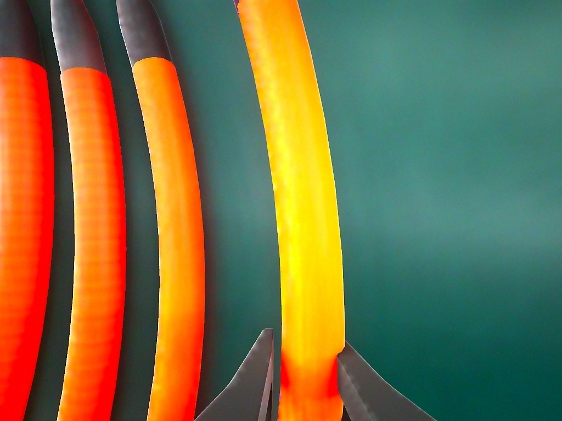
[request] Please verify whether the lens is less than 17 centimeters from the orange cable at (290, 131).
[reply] yes
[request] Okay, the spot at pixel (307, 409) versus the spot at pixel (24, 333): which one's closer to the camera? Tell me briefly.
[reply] The spot at pixel (307, 409).
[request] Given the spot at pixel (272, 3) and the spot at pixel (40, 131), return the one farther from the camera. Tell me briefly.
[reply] The spot at pixel (40, 131) is the farther one.
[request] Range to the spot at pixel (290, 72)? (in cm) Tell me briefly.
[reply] Close to 7 centimeters.
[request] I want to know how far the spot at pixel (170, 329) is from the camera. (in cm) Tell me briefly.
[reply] I'd estimate 11 centimeters.
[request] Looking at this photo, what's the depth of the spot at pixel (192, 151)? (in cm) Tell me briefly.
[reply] Its depth is about 13 centimeters.
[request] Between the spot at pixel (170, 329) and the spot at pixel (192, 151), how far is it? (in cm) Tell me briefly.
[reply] About 7 centimeters.
